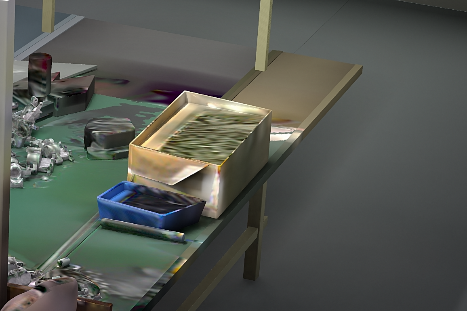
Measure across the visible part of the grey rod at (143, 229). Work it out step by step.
True size ≈ 20.1 cm
Endpoints: (100, 221), (184, 238)
Size in pixels = √((184 − 100)² + (238 − 221)²) = 86 px
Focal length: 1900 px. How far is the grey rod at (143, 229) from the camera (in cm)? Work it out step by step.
Distance from the camera = focal length × true size ÷ size in pixels = 1900 × 20.1 ÷ 86 = 444.1 cm
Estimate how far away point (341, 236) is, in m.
6.124
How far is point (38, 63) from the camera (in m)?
4.915
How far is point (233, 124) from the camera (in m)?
4.665
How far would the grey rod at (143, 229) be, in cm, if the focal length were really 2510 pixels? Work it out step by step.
Distance from the camera = focal length × true size ÷ size in pixels = 2510 × 20.1 ÷ 86 = 586.6 cm
